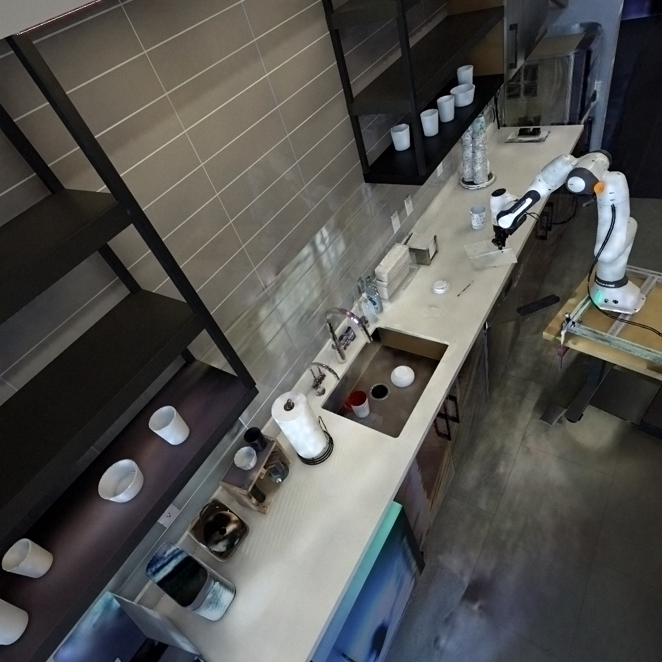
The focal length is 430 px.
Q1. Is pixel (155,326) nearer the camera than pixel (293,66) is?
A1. Yes.

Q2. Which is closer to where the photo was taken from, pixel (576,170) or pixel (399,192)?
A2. pixel (576,170)

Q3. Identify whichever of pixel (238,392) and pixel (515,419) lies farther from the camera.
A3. pixel (515,419)

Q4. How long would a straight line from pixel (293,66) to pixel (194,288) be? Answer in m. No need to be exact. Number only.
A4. 0.9

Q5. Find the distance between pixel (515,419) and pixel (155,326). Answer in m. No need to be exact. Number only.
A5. 2.3

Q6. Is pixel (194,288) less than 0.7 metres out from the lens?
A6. No.

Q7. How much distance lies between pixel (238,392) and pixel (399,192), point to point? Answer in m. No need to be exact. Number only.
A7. 1.6

